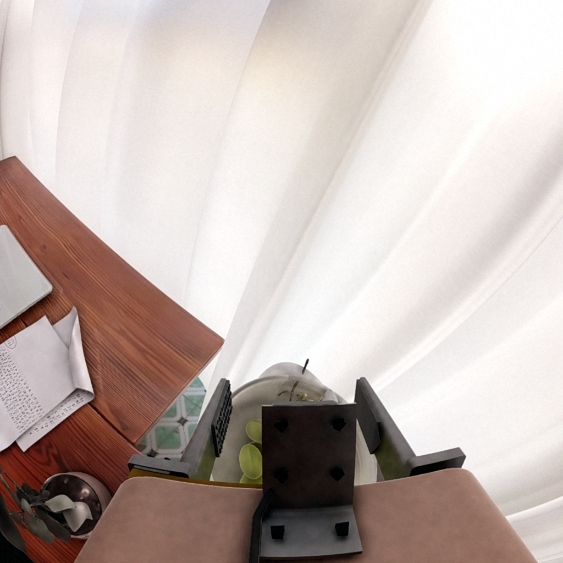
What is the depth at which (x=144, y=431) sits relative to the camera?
348 millimetres

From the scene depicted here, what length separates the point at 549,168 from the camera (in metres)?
0.134

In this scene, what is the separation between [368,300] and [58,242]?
62.5cm

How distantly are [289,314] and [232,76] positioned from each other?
41.5cm

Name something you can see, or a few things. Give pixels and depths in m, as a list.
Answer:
- potted plant [77, 518]: 0.148 m

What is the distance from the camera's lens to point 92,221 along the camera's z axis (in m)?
0.712

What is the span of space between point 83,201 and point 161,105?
410 millimetres

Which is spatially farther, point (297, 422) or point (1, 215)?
point (1, 215)

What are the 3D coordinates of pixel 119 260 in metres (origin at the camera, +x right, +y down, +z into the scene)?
(-0.339, -0.044, 0.543)

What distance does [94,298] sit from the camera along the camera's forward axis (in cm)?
46.0

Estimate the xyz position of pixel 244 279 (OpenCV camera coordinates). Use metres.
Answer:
(-0.053, -0.004, 0.421)

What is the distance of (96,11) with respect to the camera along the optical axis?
1.102ft

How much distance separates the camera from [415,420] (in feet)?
1.465

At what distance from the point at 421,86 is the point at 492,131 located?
102 mm

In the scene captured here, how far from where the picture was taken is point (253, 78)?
0.281 m

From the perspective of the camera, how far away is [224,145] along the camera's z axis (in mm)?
348

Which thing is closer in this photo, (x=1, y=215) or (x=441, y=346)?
(x=441, y=346)

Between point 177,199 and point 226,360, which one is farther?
point 177,199
